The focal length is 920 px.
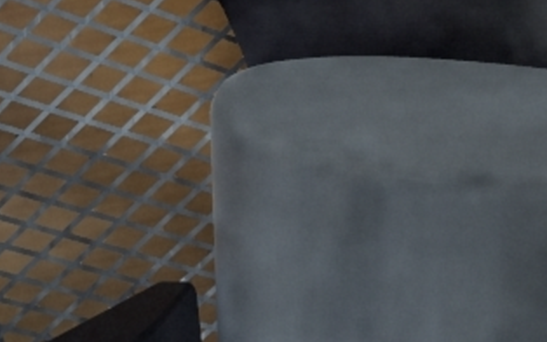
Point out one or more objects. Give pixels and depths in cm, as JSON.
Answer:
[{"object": "white container", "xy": [492, 309], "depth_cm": 8.8}]

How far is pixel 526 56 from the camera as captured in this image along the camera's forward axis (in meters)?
0.120

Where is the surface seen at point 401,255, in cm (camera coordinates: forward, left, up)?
(8.6, -1.2, -0.8)

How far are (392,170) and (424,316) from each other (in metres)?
0.016

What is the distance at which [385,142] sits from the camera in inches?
3.44

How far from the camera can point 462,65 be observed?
0.108 metres

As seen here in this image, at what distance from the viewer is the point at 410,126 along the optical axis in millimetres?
91

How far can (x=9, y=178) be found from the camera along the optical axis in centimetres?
73.2

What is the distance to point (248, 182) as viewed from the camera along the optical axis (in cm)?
9.0

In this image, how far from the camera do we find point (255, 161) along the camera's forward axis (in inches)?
3.47

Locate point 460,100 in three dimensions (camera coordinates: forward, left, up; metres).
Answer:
(0.098, -0.020, 0.008)

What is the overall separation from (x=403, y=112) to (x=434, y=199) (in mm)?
14

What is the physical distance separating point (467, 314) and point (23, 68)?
0.332 feet

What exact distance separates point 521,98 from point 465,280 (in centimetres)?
2.4

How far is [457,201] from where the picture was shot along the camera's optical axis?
0.083 metres
